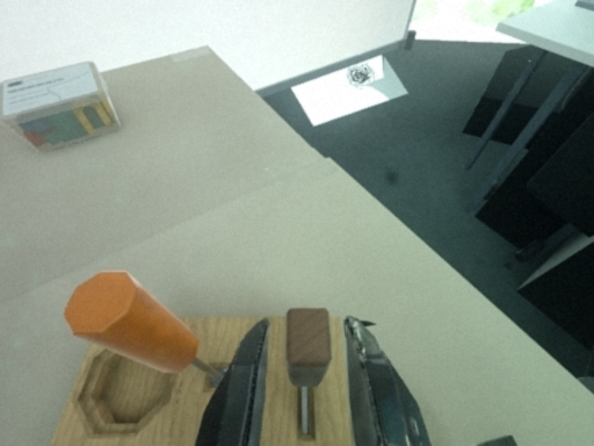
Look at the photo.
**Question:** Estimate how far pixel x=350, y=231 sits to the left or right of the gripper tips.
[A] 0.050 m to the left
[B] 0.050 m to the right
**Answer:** B

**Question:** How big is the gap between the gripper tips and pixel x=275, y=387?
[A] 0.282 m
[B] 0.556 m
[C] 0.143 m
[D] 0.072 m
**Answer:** D

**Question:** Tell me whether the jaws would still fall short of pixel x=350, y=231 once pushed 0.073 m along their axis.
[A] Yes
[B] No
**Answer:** A

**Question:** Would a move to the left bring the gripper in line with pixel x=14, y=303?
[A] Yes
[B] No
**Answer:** A

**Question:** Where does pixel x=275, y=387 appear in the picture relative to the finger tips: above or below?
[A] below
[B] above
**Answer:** A

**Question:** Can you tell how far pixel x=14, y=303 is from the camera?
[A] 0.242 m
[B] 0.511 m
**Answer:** A

